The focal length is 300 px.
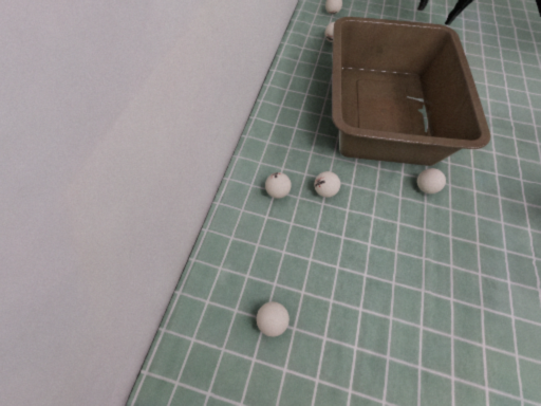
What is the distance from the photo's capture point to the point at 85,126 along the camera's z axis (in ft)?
0.615

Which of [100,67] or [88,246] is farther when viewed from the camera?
[88,246]

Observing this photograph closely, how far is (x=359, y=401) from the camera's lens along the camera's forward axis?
0.347m

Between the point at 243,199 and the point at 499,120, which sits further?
the point at 499,120

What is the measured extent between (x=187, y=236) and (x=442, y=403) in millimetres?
370

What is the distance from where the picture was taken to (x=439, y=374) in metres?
0.362

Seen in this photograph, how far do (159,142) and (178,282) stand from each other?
0.221 meters

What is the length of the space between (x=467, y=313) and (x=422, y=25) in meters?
0.512

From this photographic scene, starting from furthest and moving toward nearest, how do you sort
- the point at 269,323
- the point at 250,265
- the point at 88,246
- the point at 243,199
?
the point at 243,199, the point at 250,265, the point at 269,323, the point at 88,246

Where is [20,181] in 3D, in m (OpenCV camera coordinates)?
(-0.129, -0.011, 0.155)

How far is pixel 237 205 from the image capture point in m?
0.469

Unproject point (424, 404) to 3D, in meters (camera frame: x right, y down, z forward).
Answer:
(0.178, 0.233, 0.346)

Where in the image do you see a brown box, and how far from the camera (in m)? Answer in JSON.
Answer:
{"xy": [364, 117], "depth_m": 0.566}

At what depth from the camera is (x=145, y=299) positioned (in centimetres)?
33.1

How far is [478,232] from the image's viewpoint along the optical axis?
458 mm

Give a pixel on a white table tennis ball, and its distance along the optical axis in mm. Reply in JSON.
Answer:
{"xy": [274, 325], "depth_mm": 351}

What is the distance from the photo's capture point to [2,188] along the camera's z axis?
0.147 meters

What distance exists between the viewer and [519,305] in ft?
1.331

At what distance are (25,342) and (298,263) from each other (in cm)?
30.9
